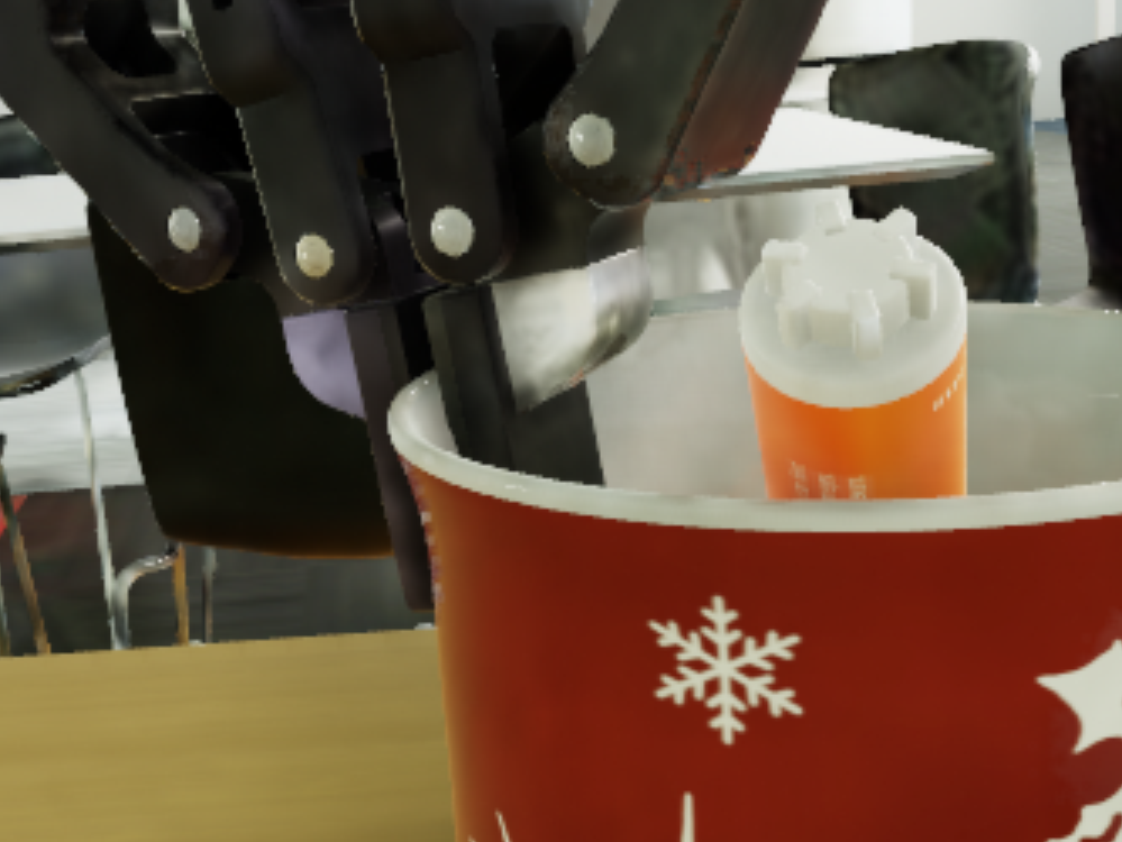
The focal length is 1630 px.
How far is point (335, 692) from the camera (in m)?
0.406
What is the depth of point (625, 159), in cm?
16.2
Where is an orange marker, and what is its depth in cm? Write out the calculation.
Location: (860, 419)
Edge pixels: (852, 219), (852, 501)
Size in the image = 501 - 219 = 282 px
Real size ≈ 2.2 cm
Depth = focal length · real size / size in the image = 1630 · 2.2 / 282 = 12.7 cm
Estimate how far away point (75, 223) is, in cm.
166.9
